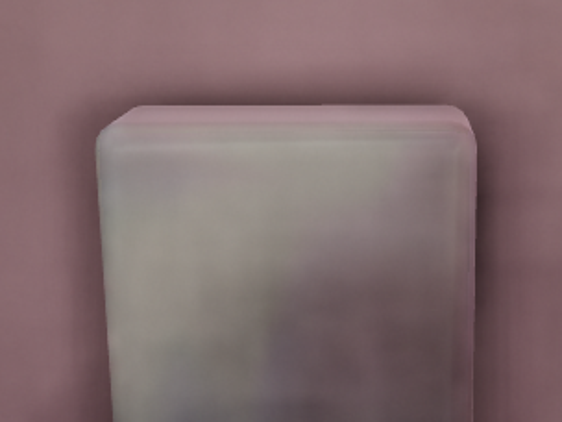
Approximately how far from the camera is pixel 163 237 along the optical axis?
102mm

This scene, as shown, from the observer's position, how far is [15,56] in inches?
4.50

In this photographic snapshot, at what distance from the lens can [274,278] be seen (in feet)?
0.334

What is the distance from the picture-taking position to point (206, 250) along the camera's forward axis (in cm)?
10.2

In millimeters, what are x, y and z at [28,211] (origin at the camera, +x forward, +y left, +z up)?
(117, 22, 0)

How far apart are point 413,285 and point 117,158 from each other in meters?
0.025

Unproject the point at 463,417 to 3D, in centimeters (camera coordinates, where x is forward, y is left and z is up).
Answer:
(10.4, -1.5, -1.7)

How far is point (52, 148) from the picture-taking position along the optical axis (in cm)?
11.6

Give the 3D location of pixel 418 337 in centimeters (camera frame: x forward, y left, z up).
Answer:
(10.2, -1.1, -1.0)

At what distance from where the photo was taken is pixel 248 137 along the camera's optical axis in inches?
3.94

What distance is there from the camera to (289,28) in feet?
0.367

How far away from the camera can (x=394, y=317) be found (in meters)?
0.102

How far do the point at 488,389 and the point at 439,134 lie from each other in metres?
0.030

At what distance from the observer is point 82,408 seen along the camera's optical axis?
0.396ft
